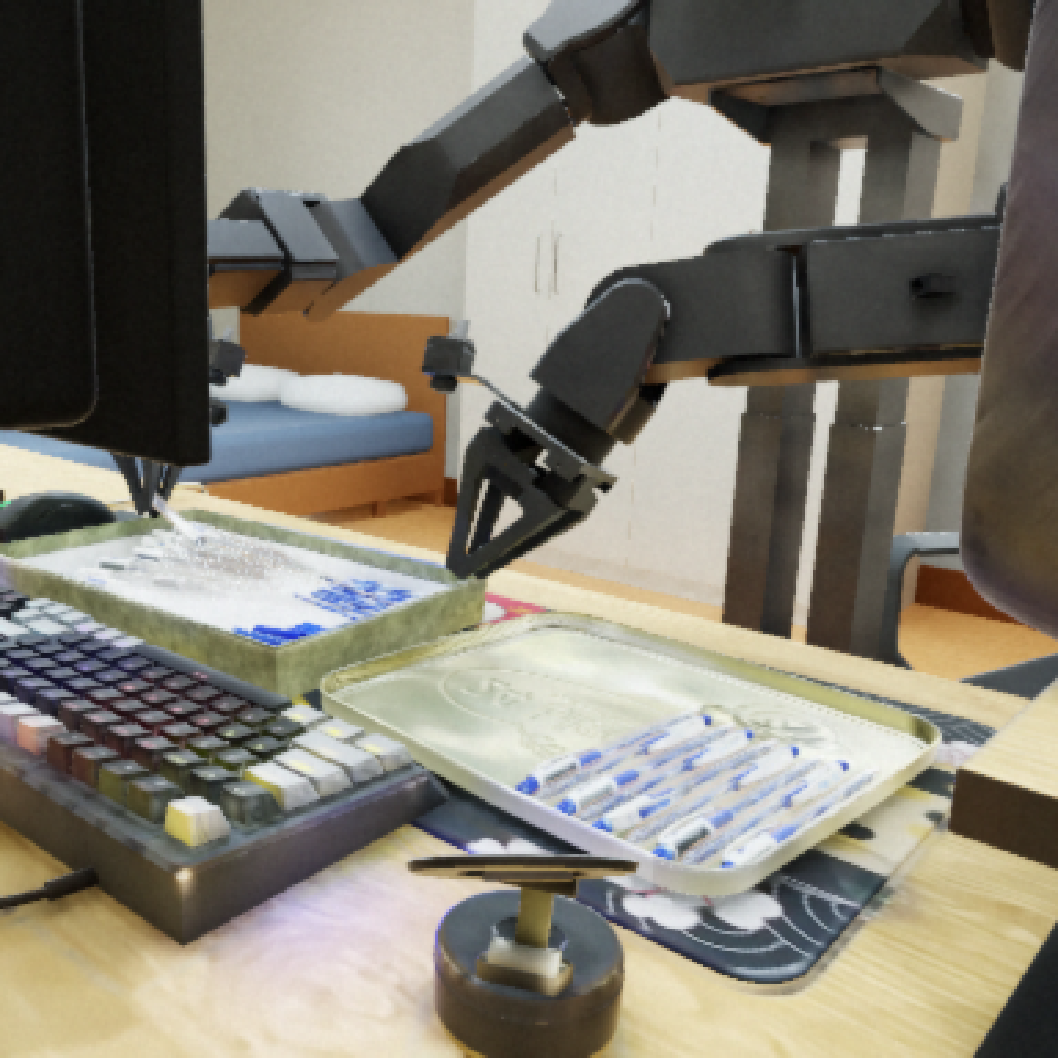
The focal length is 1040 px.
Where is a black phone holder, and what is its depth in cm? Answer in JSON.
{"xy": [530, 982], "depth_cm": 30.2}
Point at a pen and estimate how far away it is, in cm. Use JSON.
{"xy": [571, 761], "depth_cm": 47.6}
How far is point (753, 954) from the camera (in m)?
0.36
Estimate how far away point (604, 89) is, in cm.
101.9
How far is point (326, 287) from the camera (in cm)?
106.5
